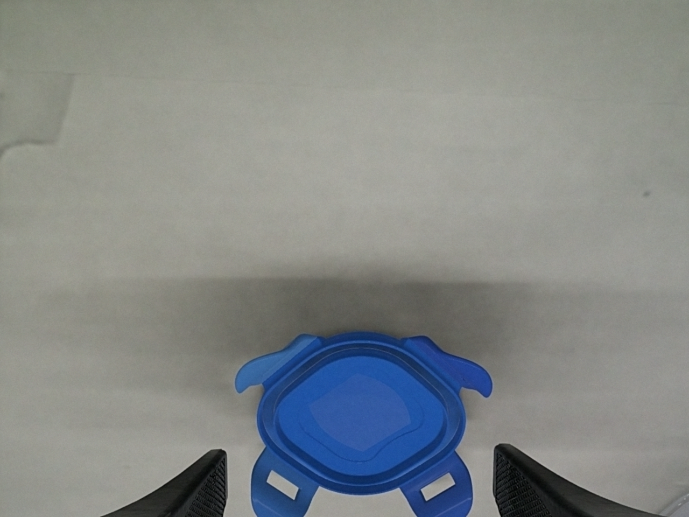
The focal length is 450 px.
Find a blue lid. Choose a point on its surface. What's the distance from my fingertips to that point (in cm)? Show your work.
Where the fingertips would meet: pixel (360, 476), depth ≈ 16.7 cm
Blue lid: pixel (378, 439), depth ≈ 19.8 cm
Forward = object depth - fingertip depth = 19.8 - 16.7 = 3.1 cm
Right of the fingertips ≈ 0.9 cm
Down from the fingertips ≈ -0.1 cm
Straight-line distance = √(forward² + right² + down²) = √(3.1² + 0.9² + (-0.1)²) = 3.2 cm
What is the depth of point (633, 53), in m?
0.132
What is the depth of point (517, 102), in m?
0.139
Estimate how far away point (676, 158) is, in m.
0.146
